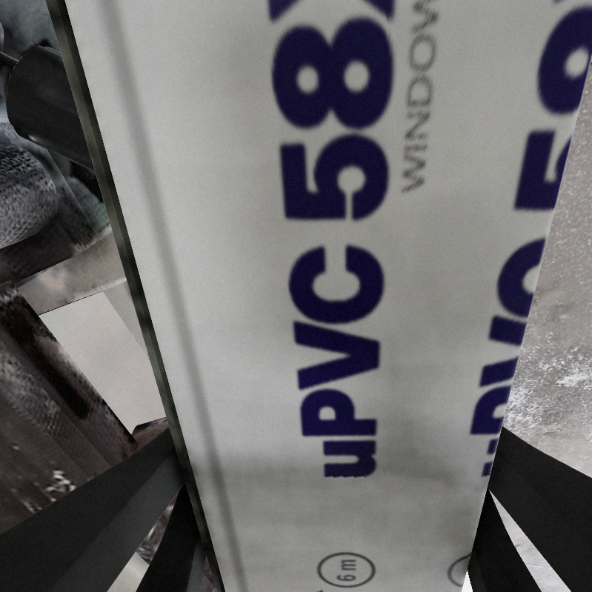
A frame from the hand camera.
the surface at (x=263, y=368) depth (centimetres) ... 6.5
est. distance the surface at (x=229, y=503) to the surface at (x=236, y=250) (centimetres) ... 5.4
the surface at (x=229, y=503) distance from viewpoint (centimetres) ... 8.0
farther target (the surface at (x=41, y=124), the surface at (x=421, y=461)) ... surface at (x=41, y=124)
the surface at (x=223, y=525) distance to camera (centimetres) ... 8.4
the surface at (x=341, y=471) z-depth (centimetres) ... 7.5
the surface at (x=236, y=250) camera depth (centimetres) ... 5.6
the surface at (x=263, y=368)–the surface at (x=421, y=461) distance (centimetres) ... 3.4
